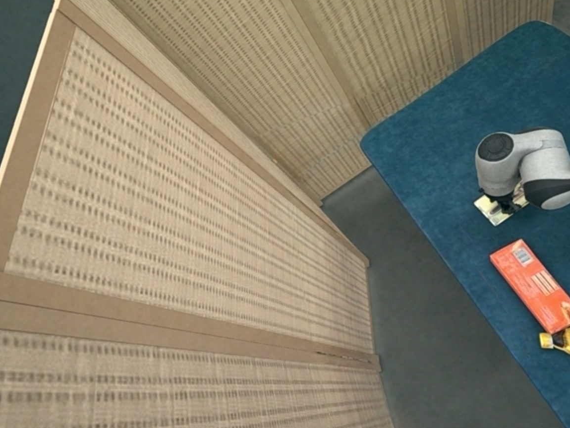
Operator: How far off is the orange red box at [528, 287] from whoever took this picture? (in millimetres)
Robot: Somewhere near 1007 mm.
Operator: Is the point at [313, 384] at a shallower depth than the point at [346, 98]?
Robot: Yes.
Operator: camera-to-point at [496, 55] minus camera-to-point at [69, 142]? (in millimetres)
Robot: by 720 mm
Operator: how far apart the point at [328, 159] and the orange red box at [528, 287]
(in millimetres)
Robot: Close to 1183 mm.
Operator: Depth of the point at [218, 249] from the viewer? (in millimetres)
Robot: Looks like 904 mm.
